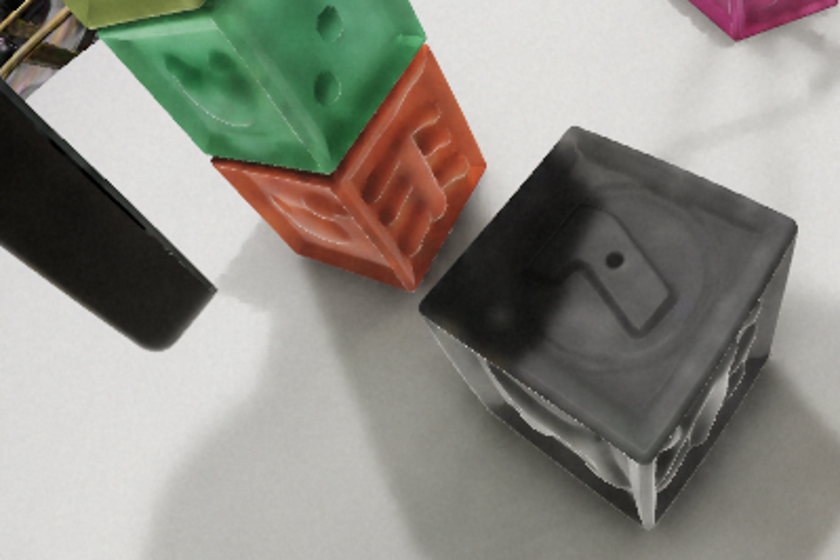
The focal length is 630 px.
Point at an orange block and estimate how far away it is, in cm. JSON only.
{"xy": [396, 234], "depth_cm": 18.1}
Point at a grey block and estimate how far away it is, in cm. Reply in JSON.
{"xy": [636, 371], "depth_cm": 9.6}
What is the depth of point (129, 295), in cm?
4.0
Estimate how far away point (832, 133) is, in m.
0.144
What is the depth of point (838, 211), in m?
0.134
